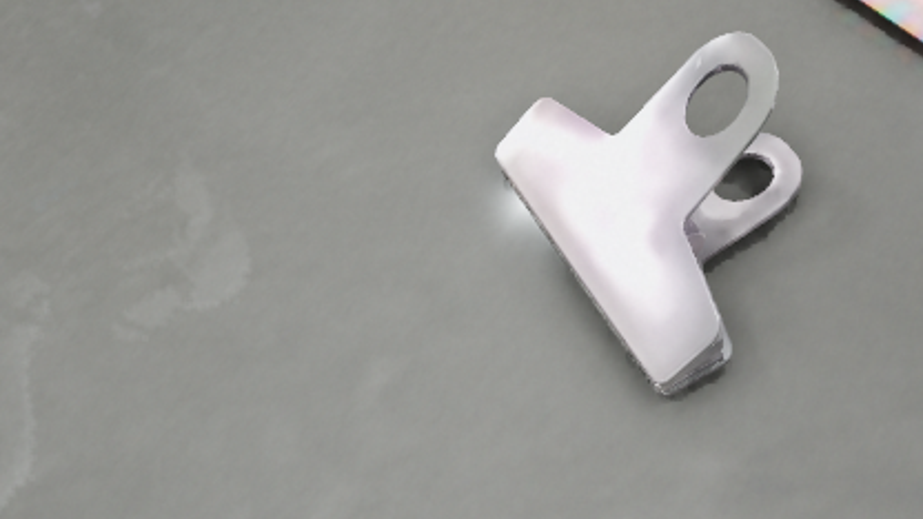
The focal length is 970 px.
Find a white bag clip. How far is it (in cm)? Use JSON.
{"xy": [657, 231], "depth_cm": 23.6}
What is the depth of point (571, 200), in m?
0.254
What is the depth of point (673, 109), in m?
0.234
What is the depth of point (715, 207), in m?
0.256
